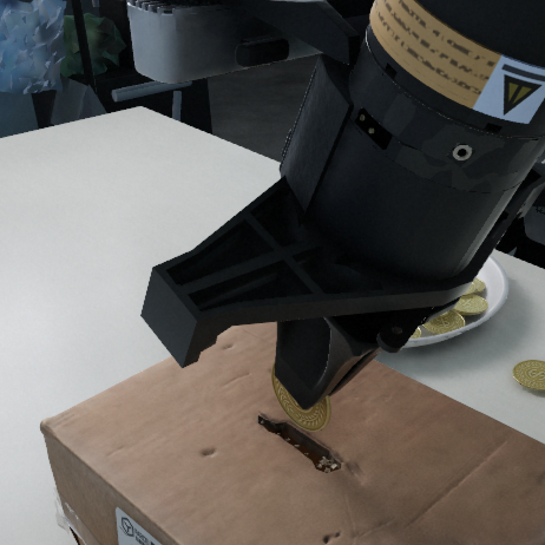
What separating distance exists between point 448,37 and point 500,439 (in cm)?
18.8

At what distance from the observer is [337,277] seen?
0.693ft

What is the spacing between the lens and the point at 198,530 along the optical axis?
26.9 cm

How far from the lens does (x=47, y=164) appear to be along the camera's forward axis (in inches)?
36.82

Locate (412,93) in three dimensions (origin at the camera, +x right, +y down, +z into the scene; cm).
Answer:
(3.4, -4.3, 17.9)

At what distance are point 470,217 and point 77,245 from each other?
58.3 cm

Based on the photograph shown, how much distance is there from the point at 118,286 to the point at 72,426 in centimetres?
33.8

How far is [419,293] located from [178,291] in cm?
7.0

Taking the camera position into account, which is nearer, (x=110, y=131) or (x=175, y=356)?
(x=175, y=356)

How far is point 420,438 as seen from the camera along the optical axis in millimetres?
304

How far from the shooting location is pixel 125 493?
0.944ft

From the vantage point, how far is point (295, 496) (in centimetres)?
28.0

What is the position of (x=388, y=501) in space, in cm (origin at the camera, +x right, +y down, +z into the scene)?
(4.3, 8.6, 27.4)

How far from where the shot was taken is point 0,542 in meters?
0.407

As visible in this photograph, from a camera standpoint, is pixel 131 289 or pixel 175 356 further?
pixel 131 289

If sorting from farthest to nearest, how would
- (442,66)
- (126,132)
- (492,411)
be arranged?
(126,132) > (492,411) > (442,66)

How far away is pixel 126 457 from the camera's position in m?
0.306
